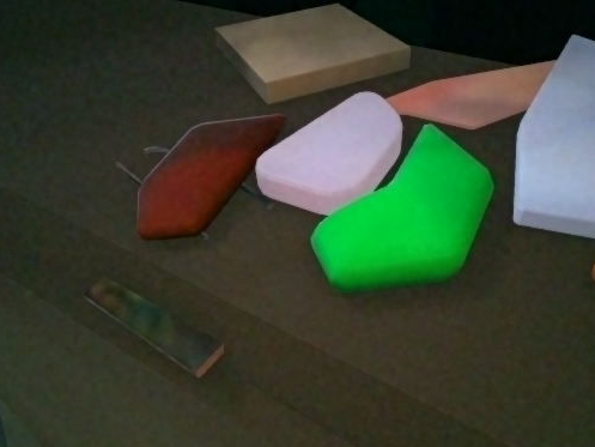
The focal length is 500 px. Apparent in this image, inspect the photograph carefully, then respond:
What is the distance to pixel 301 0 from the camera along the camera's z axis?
845 mm

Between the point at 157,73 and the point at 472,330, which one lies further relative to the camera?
the point at 157,73

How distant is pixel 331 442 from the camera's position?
0.483 feet

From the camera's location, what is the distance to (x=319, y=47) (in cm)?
25.5

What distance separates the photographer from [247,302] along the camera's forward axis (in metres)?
0.148

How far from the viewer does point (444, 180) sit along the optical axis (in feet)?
0.508

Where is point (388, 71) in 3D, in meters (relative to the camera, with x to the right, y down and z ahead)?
(0.047, -0.078, 0.253)

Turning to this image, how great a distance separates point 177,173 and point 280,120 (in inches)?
2.10

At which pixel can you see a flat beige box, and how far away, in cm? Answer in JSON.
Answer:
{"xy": [370, 52], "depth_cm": 24.7}

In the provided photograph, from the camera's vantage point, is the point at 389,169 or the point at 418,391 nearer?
the point at 418,391

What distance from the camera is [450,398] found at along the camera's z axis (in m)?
0.122

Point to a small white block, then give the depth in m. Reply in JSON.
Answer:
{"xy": [338, 176], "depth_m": 0.171}

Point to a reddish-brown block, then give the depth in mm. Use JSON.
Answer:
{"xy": [189, 185], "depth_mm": 174}

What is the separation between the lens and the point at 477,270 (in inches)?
5.98

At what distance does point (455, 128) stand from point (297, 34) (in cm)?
10.9

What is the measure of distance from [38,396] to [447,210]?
1.164ft

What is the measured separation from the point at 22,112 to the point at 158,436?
0.167 metres

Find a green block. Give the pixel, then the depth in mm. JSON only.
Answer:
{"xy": [408, 228], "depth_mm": 142}

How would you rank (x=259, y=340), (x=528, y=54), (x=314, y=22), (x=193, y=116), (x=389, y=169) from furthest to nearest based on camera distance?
(x=528, y=54)
(x=314, y=22)
(x=193, y=116)
(x=389, y=169)
(x=259, y=340)

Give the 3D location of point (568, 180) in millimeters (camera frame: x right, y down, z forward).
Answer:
(92, -15, 168)

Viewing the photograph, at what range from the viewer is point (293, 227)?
171 millimetres
